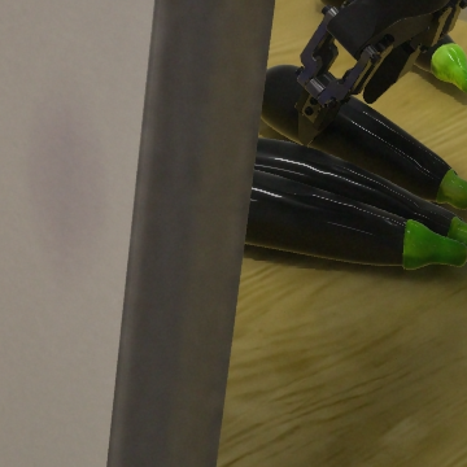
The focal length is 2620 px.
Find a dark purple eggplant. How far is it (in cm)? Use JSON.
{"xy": [309, 222], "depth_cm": 144.5}
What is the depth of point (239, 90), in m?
0.518
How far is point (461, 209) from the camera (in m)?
1.544
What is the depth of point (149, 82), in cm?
52.3
